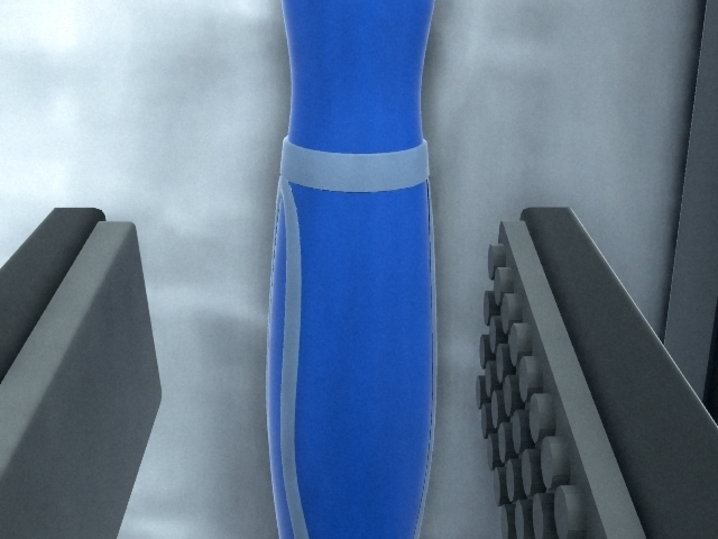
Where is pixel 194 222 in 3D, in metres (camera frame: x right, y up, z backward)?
(-0.022, 0.006, -0.109)

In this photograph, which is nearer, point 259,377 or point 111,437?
point 111,437

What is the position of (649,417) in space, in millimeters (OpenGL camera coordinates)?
(17, -9, -47)

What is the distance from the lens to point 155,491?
0.125 meters

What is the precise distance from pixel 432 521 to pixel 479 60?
6.8cm

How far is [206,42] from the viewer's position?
102 millimetres

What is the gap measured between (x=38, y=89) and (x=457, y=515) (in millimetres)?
84

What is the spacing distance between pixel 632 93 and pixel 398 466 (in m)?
0.053

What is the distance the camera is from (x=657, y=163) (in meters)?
0.101

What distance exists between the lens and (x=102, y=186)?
109 mm

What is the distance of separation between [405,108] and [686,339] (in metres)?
0.043

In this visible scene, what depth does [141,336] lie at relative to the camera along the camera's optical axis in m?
0.073

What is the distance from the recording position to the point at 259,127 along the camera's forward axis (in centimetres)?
10.5

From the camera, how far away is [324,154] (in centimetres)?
8.5

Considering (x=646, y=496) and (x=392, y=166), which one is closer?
(x=646, y=496)

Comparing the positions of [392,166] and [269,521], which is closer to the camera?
[392,166]

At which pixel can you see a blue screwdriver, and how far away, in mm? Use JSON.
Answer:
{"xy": [358, 259], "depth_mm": 88}

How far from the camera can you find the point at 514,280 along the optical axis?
2.55 inches
